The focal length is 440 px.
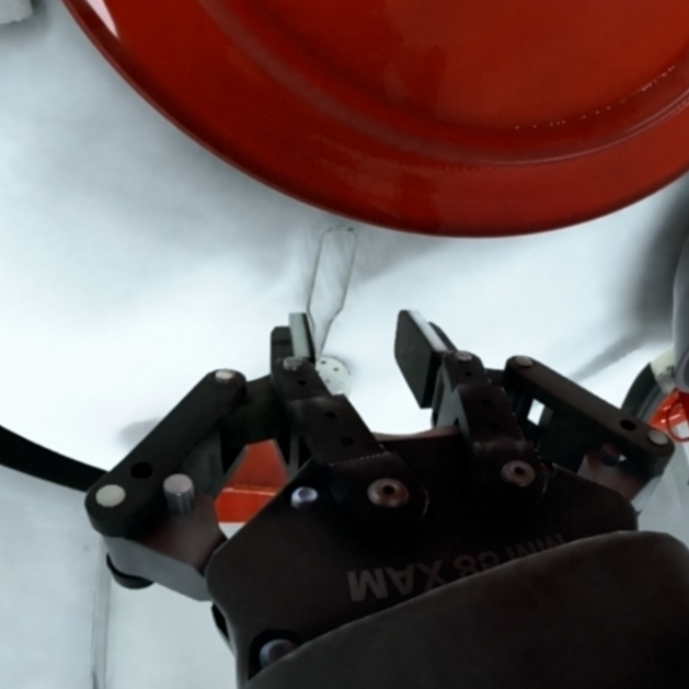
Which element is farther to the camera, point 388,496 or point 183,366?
point 183,366

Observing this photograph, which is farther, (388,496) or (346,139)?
(346,139)

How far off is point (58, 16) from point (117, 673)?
0.823 m

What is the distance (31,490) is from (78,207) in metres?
0.605

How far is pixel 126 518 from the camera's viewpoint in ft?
0.226

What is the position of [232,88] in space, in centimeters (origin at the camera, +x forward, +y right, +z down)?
(9.7, -2.7, -6.5)

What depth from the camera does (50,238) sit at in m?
0.157

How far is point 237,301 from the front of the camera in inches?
8.18

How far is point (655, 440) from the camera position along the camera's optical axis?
0.091 metres

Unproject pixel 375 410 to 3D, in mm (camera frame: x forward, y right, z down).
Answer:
(342, 24, 51)

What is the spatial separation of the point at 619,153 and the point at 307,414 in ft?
0.459

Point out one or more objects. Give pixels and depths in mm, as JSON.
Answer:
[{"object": "small steel skimmer", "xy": [336, 383], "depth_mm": 274}]

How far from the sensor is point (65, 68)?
0.318ft

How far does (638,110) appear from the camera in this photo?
12.2 cm

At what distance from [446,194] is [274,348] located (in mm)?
75

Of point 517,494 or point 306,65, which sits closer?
point 517,494

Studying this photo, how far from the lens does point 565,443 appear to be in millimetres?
112

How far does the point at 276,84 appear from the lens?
0.100 m
